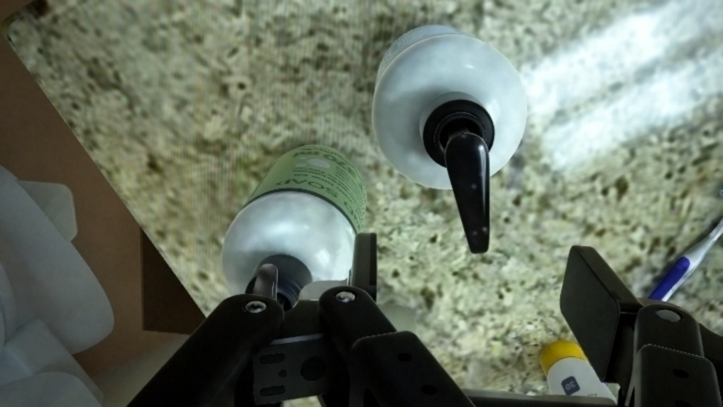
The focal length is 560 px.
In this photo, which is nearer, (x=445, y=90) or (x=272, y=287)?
(x=272, y=287)

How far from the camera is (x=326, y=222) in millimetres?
256

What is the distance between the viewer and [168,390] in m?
0.091

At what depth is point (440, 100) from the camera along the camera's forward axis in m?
0.213

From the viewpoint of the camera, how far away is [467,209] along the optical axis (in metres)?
0.179

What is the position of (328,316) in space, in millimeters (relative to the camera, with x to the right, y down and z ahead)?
(-7, 23, 115)

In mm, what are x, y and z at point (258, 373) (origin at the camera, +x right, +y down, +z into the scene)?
(-21, 35, 116)

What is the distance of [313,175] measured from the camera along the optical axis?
29.5cm

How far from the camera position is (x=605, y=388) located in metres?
0.356

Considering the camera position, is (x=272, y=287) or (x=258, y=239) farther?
(x=258, y=239)

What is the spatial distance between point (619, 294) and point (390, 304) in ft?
0.905

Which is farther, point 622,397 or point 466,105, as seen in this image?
point 466,105

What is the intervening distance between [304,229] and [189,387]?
0.528 ft

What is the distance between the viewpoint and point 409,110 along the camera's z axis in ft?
0.747

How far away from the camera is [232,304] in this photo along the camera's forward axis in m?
0.117

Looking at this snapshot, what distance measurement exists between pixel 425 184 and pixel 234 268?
0.317ft

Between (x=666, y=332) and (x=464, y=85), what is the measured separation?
0.133m
